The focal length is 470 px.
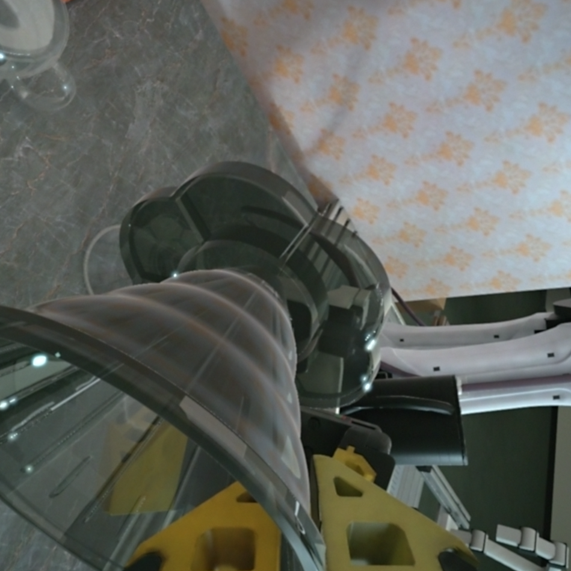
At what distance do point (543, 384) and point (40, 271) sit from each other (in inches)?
17.32

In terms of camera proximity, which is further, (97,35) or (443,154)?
(443,154)

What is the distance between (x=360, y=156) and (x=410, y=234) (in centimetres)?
17.7

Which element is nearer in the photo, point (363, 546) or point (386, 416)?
point (363, 546)

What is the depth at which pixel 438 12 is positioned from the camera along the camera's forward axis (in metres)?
0.604

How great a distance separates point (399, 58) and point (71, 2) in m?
0.416

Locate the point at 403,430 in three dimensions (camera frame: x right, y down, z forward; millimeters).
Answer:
(73, 90, 292)

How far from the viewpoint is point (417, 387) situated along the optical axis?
0.303 meters

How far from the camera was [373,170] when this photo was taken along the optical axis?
80.5cm

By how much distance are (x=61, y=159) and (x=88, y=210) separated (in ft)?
0.178

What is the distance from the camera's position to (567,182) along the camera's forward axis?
2.270 feet

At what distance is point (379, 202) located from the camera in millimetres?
848

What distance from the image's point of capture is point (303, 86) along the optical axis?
74.6 centimetres

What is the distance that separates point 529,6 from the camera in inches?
22.18

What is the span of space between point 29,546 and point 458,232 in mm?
745

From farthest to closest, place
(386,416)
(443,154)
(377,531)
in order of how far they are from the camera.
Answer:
1. (443,154)
2. (386,416)
3. (377,531)

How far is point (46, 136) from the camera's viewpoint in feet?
1.500

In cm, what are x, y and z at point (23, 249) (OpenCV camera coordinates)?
(-23.9, -3.3, 43.0)

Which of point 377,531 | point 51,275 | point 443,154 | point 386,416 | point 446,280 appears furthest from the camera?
point 446,280

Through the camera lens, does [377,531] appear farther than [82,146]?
No

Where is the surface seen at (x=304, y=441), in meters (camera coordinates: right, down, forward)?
(0.010, 0.078, 0.236)

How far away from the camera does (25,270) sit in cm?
42.9
